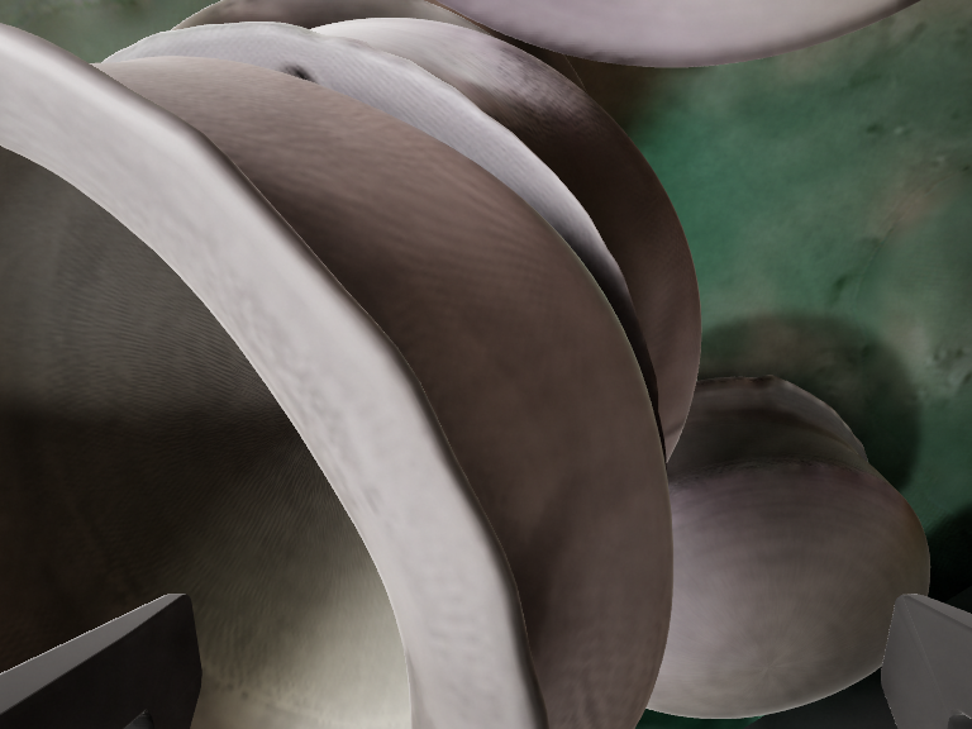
Input: Is the gripper going to be short of pixel (616, 234) even after moving 26 cm in the direction it points? Format: JSON
Output: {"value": false}
Input: I'm aiming for pixel (43, 429): left or right from here? Format: JSON
Output: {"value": "left"}
Input: Moving forward 7 cm along where it's aimed, does the hand stay short of pixel (43, 429)? Format: JSON
Output: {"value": true}
Input: How far does pixel (940, 441) sit to either side of the jaws, in cm? Format: JSON Count right as positive.
Output: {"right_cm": 25.1}
Input: Relative to my gripper, is pixel (616, 234) on the left or the right? Format: JSON
Output: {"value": "right"}
Input: Operator here: in the gripper camera, should I jog up or down to aim at pixel (616, 234)? Format: JSON
Output: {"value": "up"}
